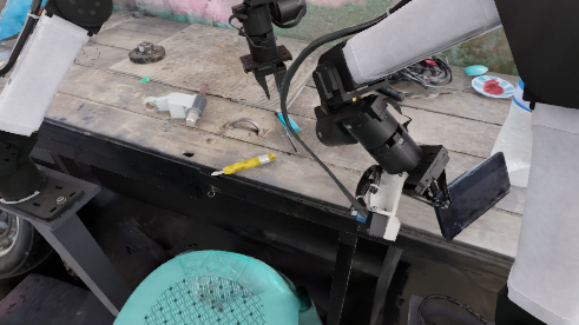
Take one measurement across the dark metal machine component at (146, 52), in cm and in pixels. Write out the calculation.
Actual span ≈ 11.1 cm
Edge pixels: (129, 52), (166, 52)
Span in pixels = 166 − 129 = 37 px
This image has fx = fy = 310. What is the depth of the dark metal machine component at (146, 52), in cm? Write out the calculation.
Distance = focal length × actual span / span in pixels = 310 × 11.1 / 37 = 93.0 cm
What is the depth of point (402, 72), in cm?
84.8
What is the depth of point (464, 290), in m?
0.57
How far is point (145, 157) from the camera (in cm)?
67.4
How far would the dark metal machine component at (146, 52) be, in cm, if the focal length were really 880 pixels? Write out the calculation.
Distance = focal length × actual span / span in pixels = 880 × 11.1 / 37 = 264.0 cm
